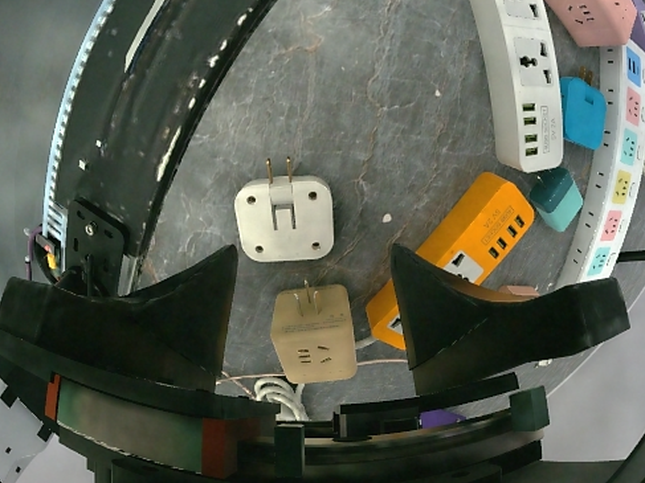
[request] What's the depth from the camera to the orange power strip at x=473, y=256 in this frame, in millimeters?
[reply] Roughly 184 mm.
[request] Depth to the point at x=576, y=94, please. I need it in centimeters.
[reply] I'd estimate 13.9 cm.
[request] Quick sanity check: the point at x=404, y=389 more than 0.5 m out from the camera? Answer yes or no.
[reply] No
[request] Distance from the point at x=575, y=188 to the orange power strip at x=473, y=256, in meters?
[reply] roughly 0.118 m
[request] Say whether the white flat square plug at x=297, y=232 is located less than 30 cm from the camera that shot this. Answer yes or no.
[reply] Yes
